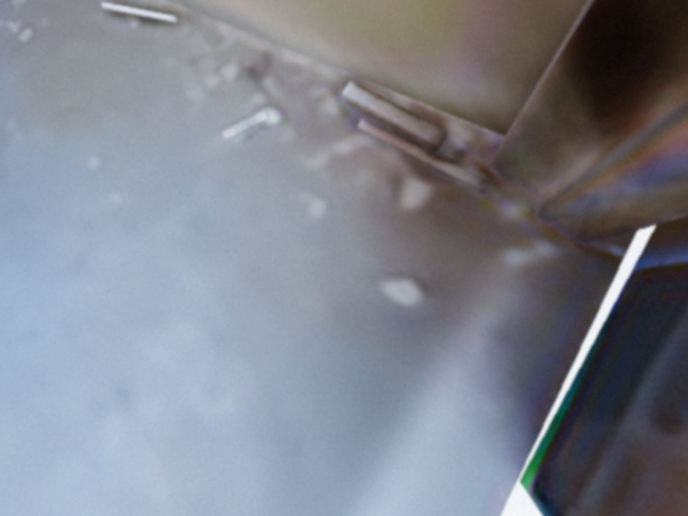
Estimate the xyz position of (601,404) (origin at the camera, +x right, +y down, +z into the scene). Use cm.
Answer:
(17.0, 9.5, 20.1)

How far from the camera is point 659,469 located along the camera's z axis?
0.473 ft

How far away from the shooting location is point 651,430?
0.157m

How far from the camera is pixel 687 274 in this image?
185 mm

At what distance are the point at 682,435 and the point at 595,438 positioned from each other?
0.191ft

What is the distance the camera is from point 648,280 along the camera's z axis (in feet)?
0.712

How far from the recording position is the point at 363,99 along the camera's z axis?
0.858 feet

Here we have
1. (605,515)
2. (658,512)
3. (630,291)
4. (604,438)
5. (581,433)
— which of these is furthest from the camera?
(630,291)

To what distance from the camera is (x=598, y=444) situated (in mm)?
187

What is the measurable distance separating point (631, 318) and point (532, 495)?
0.144 meters

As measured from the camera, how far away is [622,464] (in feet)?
0.538

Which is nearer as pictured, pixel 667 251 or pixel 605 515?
pixel 605 515

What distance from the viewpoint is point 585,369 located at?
0.235 metres

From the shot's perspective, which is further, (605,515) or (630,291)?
(630,291)

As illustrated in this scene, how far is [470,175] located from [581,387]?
0.595ft

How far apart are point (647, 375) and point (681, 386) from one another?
24 millimetres

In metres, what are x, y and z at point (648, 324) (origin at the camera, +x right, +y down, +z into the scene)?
(0.201, 0.042, 0.195)
